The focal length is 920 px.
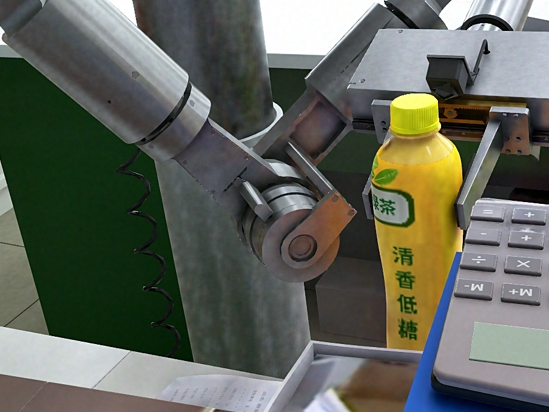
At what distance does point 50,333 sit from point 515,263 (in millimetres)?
1789

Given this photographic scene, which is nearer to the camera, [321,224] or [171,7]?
[321,224]

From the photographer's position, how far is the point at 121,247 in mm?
1900

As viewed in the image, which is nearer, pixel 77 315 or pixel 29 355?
pixel 29 355

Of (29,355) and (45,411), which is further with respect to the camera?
(29,355)

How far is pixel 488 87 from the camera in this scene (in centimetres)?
66.6

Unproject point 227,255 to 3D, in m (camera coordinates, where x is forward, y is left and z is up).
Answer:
(1.080, 0.055, -0.058)

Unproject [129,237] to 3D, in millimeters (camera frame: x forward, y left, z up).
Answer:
(1877, 294, -64)

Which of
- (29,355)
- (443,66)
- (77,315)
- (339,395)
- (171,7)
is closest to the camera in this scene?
(339,395)

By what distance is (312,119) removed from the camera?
2.721 ft

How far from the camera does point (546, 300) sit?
45.5cm

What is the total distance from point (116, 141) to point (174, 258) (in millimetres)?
682

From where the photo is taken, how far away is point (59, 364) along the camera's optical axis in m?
0.81

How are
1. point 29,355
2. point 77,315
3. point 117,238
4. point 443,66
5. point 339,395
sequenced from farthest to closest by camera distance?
point 77,315
point 117,238
point 29,355
point 443,66
point 339,395

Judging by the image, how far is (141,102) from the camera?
2.244 ft

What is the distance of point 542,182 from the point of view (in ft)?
4.71

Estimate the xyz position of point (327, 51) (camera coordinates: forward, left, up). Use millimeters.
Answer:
(1488, -85, 248)

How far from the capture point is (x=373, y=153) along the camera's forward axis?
5.055ft

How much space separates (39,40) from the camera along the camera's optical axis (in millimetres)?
649

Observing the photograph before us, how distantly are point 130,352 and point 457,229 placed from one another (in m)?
0.33

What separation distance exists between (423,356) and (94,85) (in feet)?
1.12

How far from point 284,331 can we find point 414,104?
602mm

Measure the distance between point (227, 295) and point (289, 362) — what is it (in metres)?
0.14
